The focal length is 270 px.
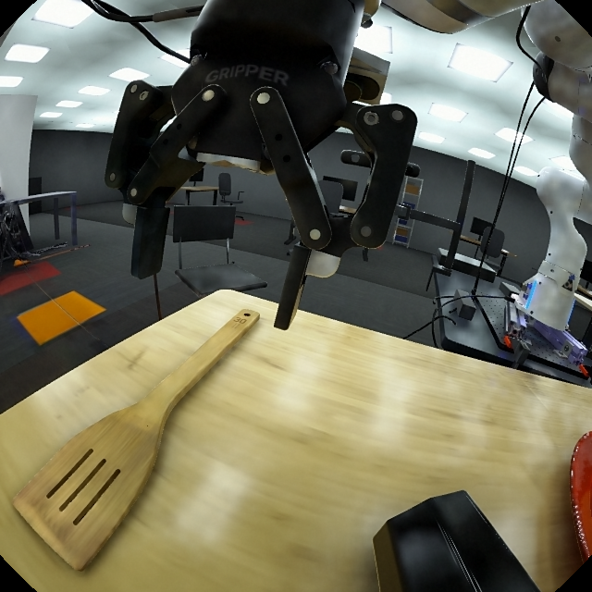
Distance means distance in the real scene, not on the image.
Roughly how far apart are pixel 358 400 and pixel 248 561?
6.06 inches

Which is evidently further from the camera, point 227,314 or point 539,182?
point 539,182

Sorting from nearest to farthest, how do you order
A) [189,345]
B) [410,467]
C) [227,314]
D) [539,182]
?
1. [410,467]
2. [189,345]
3. [227,314]
4. [539,182]

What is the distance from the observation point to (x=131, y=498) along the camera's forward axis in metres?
0.09

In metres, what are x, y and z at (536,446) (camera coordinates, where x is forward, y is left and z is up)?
(0.153, -0.223, -0.140)

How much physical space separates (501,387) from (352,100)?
1.087 feet

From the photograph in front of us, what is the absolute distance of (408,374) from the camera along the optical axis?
0.840 ft

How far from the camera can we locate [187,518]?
0.10 meters

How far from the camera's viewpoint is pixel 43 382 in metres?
0.91

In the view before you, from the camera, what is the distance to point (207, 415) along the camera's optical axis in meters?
0.17

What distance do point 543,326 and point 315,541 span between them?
33.10 inches

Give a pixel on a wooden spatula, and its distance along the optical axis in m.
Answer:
(96, 456), 0.107 m

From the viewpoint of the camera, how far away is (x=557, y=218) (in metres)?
0.41

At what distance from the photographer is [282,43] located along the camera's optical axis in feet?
0.23

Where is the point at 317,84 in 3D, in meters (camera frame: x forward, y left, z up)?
(0.083, -0.009, 0.083)

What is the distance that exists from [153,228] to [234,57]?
0.302 feet

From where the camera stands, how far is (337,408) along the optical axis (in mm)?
200

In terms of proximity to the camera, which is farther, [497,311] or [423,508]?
[497,311]
